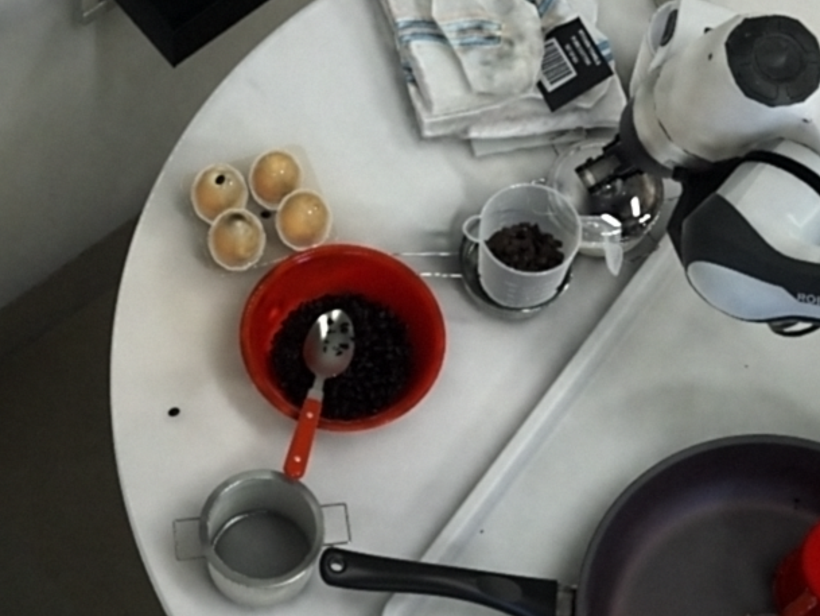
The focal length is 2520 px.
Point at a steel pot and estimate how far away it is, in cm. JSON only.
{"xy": [237, 538], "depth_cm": 197.5}
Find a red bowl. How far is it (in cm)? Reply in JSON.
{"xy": [428, 322], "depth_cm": 202.5}
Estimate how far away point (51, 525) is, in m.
2.750
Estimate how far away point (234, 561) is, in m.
1.966
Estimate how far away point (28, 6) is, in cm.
233.7
